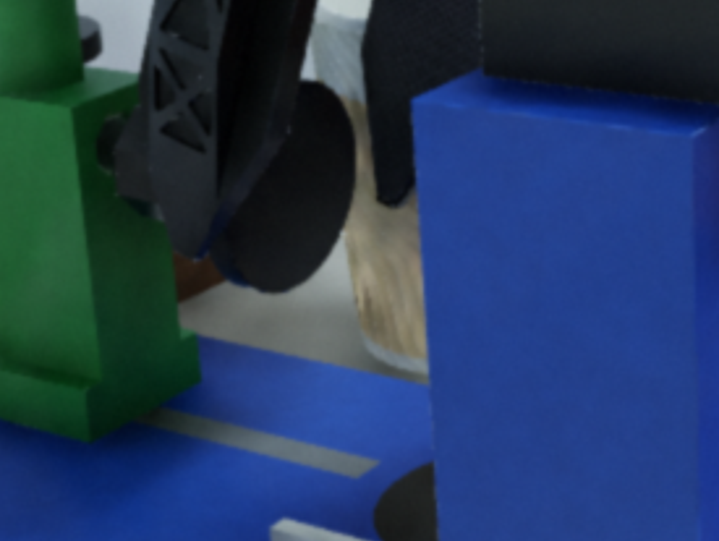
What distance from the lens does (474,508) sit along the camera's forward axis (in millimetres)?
301

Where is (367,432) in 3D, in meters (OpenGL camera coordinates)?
(0.002, -0.032, -0.418)

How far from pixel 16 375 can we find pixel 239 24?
0.373 ft

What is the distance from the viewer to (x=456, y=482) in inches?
11.87

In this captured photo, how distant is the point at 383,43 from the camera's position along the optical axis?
0.41 m

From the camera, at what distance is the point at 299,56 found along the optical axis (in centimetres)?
35.0

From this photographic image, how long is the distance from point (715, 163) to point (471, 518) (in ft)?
0.22

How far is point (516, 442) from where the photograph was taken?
0.29 meters

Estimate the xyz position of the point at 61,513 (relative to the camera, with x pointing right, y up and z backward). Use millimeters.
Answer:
(-55, -44, -395)

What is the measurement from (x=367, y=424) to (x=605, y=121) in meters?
0.16

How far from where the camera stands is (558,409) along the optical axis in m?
0.29

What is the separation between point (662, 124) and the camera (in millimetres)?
266

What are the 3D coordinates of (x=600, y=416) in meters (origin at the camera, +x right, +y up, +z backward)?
(0.032, -0.019, -0.283)

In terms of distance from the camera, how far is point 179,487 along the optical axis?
401mm

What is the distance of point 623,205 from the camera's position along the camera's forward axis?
0.27 m
